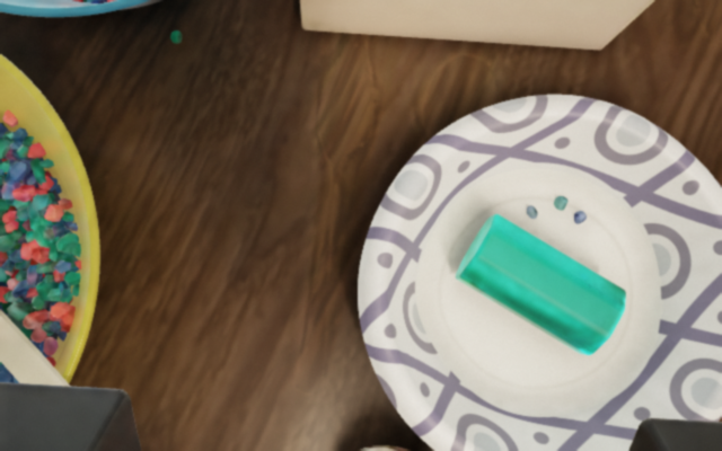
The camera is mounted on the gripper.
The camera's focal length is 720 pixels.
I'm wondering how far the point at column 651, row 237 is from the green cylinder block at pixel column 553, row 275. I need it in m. 0.056
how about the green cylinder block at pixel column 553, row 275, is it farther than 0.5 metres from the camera nope
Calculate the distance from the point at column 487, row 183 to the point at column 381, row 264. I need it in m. 0.067
